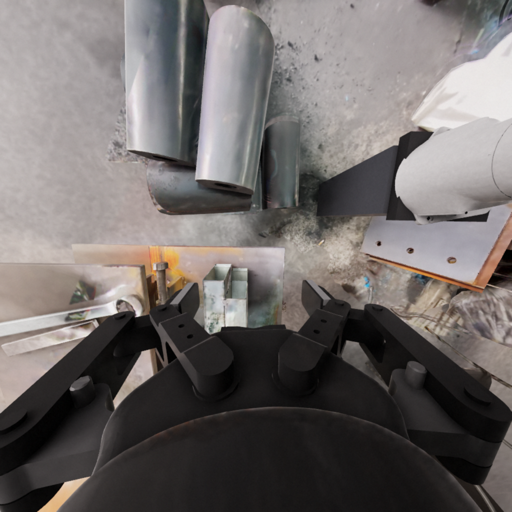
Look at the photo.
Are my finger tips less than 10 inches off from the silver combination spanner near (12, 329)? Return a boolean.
false
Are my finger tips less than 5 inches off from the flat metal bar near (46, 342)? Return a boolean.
false
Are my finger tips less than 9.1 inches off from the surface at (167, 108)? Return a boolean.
false
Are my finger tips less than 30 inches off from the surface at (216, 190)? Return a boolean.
true
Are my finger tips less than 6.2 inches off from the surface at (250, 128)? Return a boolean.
false
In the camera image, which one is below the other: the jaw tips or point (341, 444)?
point (341, 444)
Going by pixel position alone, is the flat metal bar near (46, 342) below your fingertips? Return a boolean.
true
